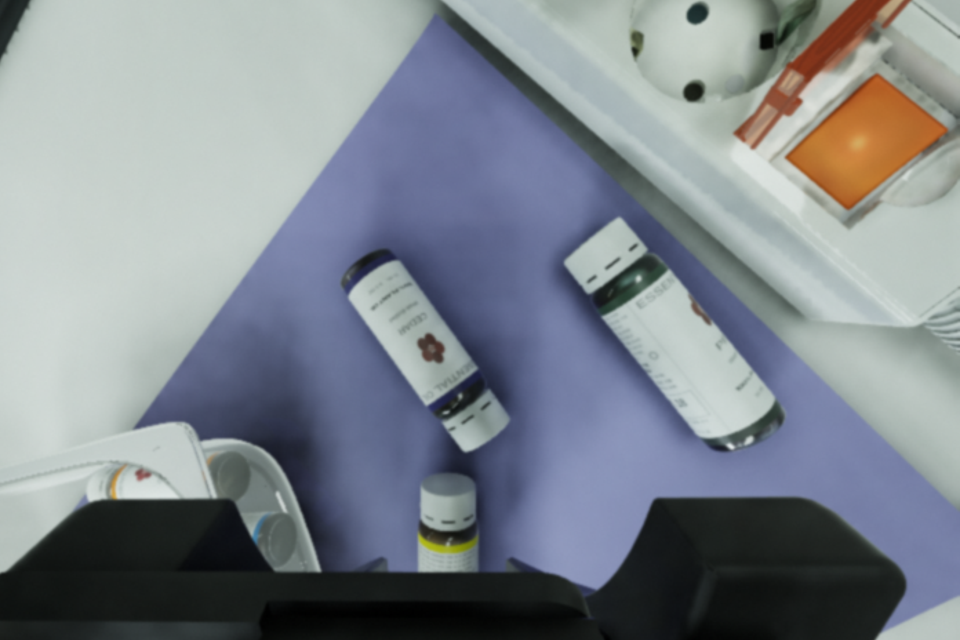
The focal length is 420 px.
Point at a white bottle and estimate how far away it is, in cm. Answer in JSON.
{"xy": [440, 384], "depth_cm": 14.4}
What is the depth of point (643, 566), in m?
0.053
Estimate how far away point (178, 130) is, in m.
0.184
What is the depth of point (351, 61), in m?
0.160
